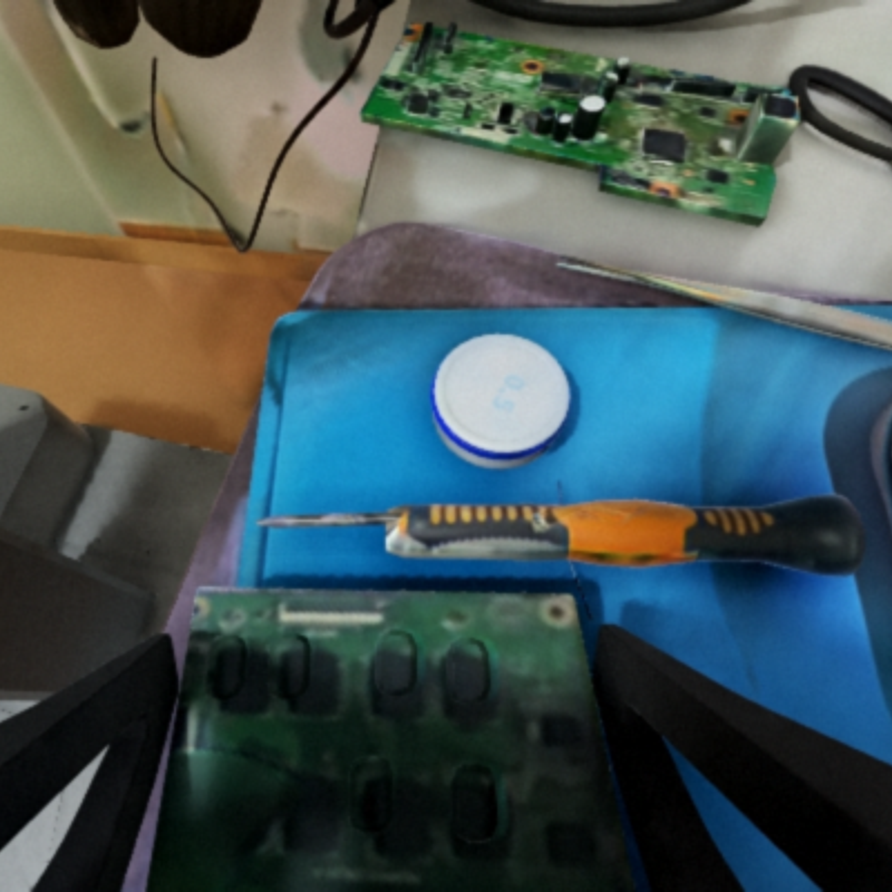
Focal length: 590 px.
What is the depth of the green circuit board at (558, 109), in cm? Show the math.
Real span ≈ 13.8 cm
Endpoints: (383, 71), (776, 158)
Span in the image = sqrt((776 - 383)^2 + (158 - 71)^2) = 403 px
Distance = focal length * real span / span in the image = 590 * 13.8 / 403 = 20.2 cm
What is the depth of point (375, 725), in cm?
10.9
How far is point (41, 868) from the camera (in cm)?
58.5
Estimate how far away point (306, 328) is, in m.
0.17
